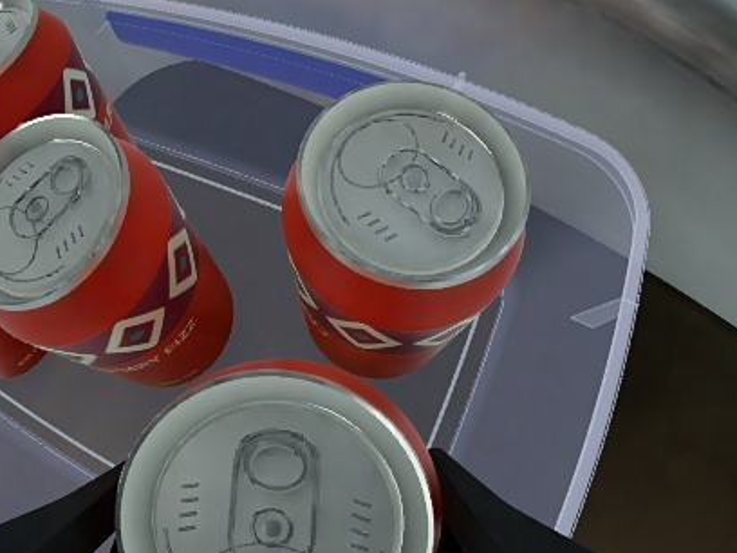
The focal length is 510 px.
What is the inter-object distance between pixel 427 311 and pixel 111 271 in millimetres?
75

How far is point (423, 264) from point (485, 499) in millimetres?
52

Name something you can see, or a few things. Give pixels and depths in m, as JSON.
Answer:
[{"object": "red can", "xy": [378, 201], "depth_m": 0.115}]

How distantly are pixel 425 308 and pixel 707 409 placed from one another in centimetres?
21.0

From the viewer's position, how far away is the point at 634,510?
0.206m

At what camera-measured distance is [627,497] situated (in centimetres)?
20.8

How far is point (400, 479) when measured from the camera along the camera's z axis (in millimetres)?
84

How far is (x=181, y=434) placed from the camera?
84mm

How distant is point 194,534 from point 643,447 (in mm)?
221

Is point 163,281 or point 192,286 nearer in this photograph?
point 163,281

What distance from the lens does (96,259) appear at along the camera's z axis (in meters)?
0.103

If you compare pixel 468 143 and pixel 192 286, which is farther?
pixel 192 286

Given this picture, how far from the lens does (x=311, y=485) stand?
0.081 m

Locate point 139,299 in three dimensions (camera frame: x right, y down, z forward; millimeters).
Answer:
(-58, 6, 121)

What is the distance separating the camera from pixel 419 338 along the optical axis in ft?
0.431

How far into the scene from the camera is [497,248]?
11.2 centimetres

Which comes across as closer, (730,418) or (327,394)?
(327,394)

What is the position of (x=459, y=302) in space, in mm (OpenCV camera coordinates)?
(21, 6, 117)
